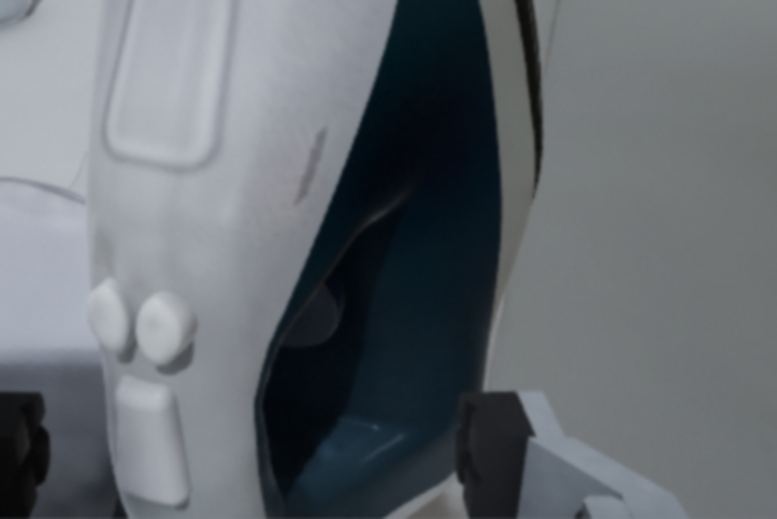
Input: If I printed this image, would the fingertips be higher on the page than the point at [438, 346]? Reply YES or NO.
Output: NO
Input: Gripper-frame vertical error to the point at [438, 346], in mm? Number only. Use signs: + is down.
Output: 15
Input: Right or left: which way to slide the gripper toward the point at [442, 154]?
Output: right
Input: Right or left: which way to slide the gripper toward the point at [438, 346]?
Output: right
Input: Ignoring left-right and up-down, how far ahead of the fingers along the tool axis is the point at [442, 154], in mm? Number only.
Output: 36
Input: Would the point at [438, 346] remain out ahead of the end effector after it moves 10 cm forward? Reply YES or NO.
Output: NO
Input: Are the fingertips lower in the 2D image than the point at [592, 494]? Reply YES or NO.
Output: NO
